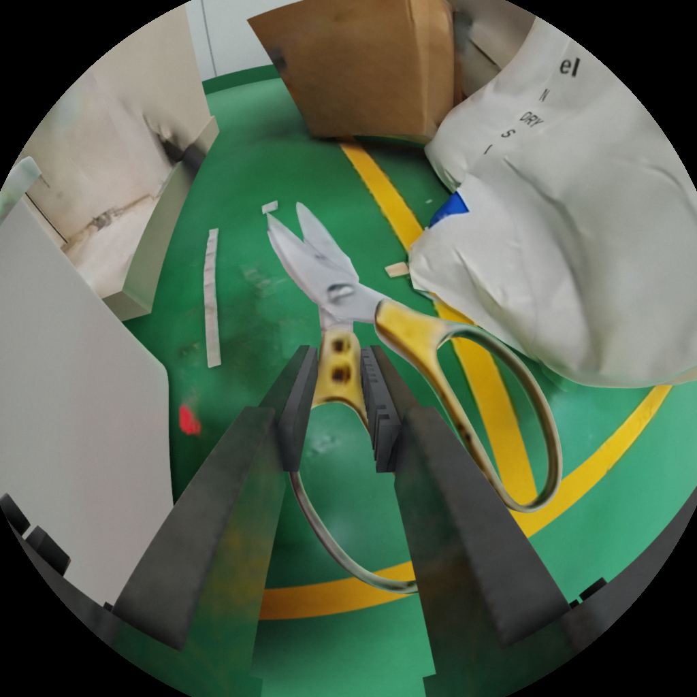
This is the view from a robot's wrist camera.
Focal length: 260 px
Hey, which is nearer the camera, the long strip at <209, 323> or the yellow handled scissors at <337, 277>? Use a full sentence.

The nearer to the camera, of the long strip at <209, 323> and the yellow handled scissors at <337, 277>, is the yellow handled scissors.

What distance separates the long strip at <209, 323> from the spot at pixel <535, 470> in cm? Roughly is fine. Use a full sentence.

The long strip at <209, 323> and the spot at pixel <535, 470> sit about 50 cm from each other.

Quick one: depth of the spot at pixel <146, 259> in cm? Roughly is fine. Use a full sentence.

The camera is separated from the spot at pixel <146, 259> by 33 cm.

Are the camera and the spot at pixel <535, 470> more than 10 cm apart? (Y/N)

Y

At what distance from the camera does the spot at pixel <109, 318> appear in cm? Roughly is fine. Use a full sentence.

From the viewpoint of this photo, the spot at pixel <109, 318> is 18 cm away.

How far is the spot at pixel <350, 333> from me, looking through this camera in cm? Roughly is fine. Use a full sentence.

The distance from the camera to the spot at pixel <350, 333> is 11 cm.

